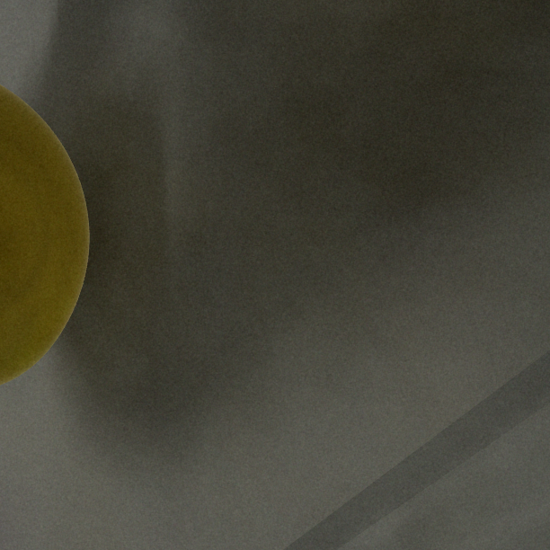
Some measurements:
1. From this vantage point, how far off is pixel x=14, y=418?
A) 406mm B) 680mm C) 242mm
C)
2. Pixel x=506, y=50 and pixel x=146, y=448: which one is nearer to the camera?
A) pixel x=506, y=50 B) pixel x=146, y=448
A)
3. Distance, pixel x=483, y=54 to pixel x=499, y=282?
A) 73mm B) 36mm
B)
